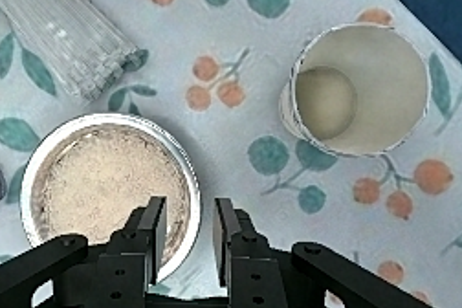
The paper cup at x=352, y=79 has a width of 0.092 metres.
